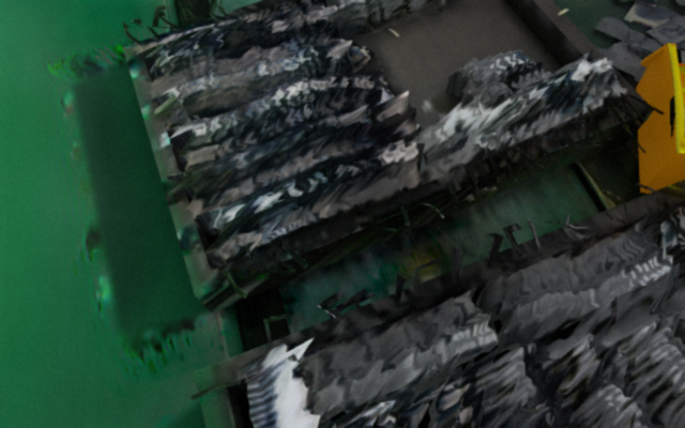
depth of the point at (587,357):
34.2 cm
camera range to the point at (615,82):
43.7 cm
Euclidean distance the point at (31,149) to the point at (184,293):
24.5 cm
distance the point at (615,82) to the point at (526,44):
11.3 cm
